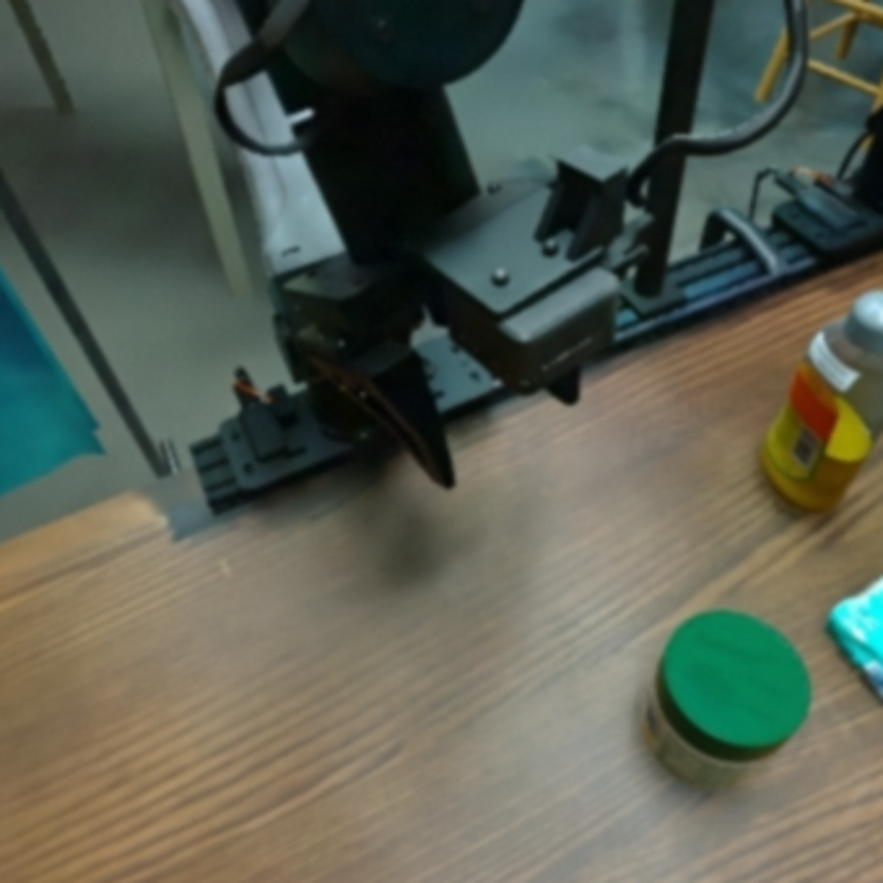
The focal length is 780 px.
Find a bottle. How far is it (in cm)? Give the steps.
Location: (842, 406)
Edges: (787, 398), (877, 440)
Span in pixels = √((877 − 787)² + (440 − 398)²) = 99 px
Actual span ≈ 5.6 cm
Depth = focal length × actual span / span in pixels = 780 × 5.6 / 99 = 44.1 cm
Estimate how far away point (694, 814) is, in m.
0.417
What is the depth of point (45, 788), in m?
0.458
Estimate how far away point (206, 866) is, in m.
0.424
